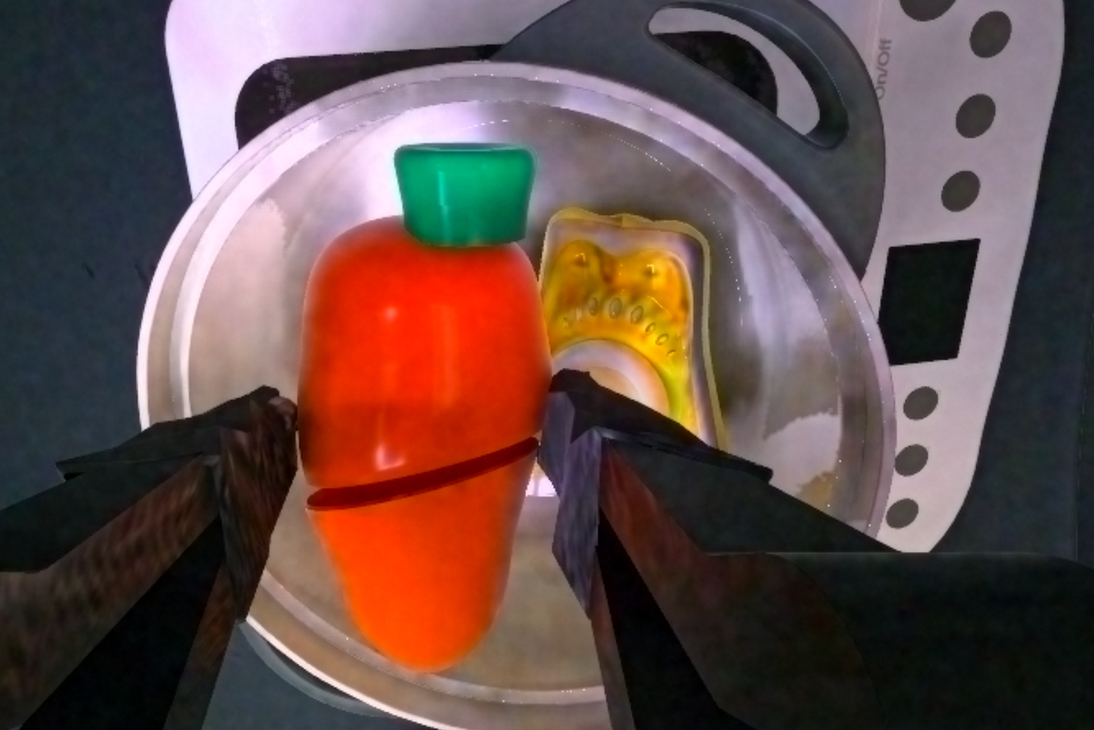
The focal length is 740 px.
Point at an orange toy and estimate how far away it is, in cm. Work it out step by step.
Position in the image: (396, 378)
Edge pixels: (424, 143), (424, 471)
Apparent size = 471 - 143 = 328 px
Actual size: about 4.1 cm
Distance from the camera = focal length * actual size / apparent size = 740 * 4.1 / 328 = 9.2 cm
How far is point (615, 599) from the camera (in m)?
0.08
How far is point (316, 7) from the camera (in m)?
0.15
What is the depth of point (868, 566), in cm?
4.3
